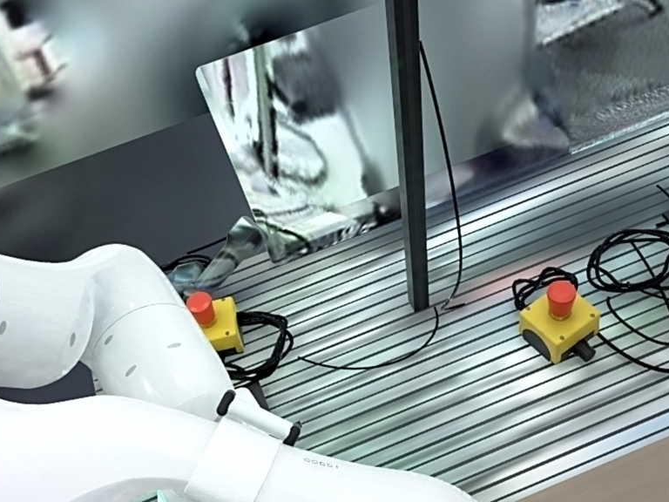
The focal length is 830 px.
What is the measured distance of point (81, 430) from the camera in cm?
41.7

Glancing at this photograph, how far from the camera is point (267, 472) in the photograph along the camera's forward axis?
1.377ft

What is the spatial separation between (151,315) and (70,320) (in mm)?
97

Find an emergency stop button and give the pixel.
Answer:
(572, 319)

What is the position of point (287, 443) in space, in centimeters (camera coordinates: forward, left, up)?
(45.2, 2.6, -10.5)

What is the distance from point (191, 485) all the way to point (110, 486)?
0.132ft

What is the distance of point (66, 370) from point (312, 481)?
14.28 inches

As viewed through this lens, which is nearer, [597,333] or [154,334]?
[154,334]

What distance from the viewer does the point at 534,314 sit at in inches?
43.78

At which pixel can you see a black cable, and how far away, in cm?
(433, 93), 82.3 cm

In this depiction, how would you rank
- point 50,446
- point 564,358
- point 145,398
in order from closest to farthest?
1. point 50,446
2. point 145,398
3. point 564,358

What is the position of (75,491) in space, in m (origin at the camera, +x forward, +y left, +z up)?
(0.406, 0.129, -0.119)

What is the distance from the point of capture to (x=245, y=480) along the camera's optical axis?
41.5 centimetres

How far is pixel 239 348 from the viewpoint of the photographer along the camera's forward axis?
3.922 feet

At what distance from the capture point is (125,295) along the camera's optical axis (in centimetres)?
78.3

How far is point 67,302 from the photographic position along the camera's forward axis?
2.275 ft

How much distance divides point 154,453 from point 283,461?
66 millimetres

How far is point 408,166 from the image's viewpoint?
93.5 cm

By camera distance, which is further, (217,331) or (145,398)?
(217,331)
